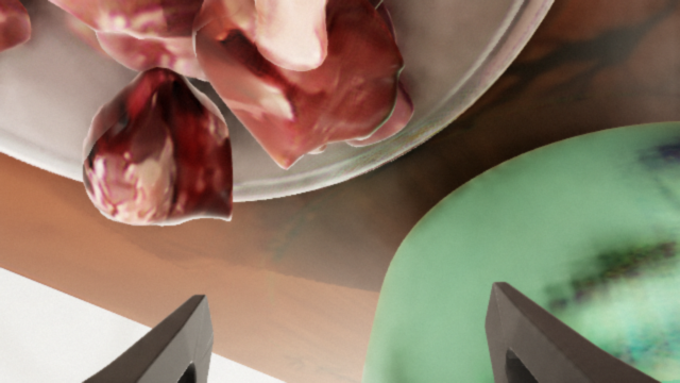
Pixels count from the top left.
- depth of the point at (634, 196) (cm): 17.1
- the point at (634, 196) left or right of hand: right
- the point at (1, 42) from gripper fingertips (cm): 15.9
- vertical aim offset for the point at (287, 149), gripper frame (cm): up: 1.5
- left or right from the jaws to the point at (287, 149): left
- the point at (287, 149) forward separation from fingertips along the gripper's axis (cm): 5.4
